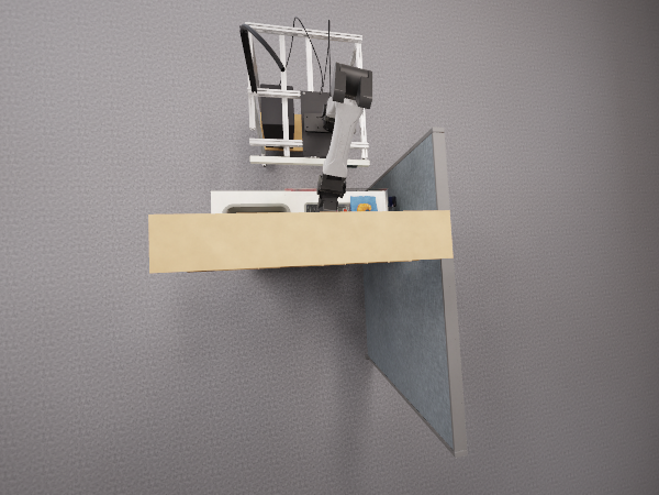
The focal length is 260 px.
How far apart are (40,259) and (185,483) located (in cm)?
143.3

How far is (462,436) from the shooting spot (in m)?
0.79

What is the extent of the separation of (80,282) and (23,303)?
0.27 m

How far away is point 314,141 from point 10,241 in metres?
1.68

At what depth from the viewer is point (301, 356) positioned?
157.3cm

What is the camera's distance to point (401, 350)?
1.14 metres

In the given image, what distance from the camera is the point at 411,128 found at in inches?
70.74

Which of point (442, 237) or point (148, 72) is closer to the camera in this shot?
point (442, 237)

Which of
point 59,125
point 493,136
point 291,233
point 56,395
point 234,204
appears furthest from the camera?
point 493,136

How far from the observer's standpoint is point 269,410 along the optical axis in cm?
152.3

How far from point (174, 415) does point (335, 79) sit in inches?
70.27

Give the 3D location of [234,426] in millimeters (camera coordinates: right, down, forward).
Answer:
(-540, 1024, 1487)

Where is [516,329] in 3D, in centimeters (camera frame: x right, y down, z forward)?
(134.4, 58.6, 182.4)

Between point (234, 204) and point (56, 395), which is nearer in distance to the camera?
point (234, 204)

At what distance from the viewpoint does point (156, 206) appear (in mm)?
1504

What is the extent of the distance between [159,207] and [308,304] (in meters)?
1.02

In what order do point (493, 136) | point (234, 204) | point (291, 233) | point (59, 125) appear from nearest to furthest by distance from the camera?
point (291, 233) → point (234, 204) → point (59, 125) → point (493, 136)

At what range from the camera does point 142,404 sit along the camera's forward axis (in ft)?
4.67

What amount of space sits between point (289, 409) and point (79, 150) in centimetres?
188.0

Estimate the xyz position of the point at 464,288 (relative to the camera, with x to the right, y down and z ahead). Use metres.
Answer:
(0.937, 0.287, 1.779)

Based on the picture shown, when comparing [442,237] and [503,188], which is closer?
[442,237]

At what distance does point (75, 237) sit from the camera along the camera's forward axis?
1429mm

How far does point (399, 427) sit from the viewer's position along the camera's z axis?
1.64 metres
